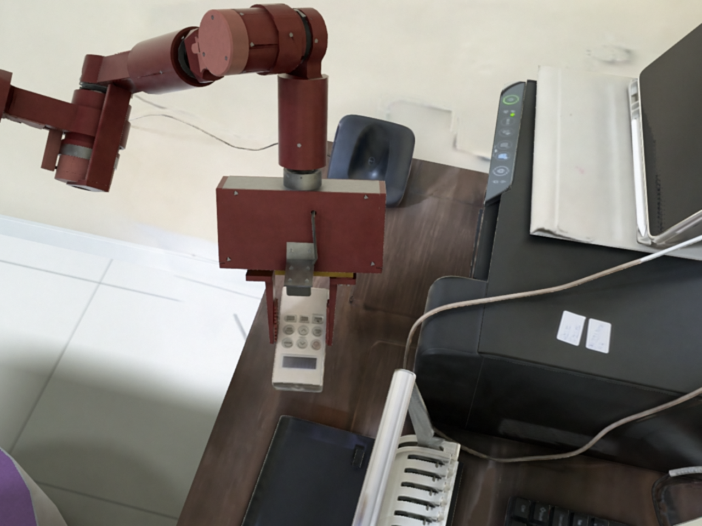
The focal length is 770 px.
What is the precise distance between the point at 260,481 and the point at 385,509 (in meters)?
0.134

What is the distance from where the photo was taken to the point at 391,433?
62.1 centimetres

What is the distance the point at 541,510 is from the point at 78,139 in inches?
26.03

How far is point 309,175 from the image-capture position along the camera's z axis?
28.70 inches

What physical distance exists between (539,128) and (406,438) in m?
0.373

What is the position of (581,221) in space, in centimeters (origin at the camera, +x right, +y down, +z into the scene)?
(23.7, -4.3, 79.4)

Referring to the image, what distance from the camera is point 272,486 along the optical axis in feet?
2.589

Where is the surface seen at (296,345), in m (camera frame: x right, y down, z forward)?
(-0.056, 0.086, 0.808)

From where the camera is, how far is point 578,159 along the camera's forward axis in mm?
843

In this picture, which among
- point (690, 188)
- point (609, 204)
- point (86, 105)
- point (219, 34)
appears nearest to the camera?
point (219, 34)

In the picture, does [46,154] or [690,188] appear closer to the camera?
[690,188]

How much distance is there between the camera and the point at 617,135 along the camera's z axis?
34.04 inches

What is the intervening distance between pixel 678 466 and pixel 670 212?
0.875 feet

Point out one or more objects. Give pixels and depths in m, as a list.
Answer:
- white stylus (641, 226): 0.781 m
- beige cable (451, 306): 0.732 m

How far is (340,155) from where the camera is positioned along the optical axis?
1018 mm

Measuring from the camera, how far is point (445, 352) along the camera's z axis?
725 mm

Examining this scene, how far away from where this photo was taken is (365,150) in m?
1.026

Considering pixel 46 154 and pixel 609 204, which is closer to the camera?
pixel 609 204
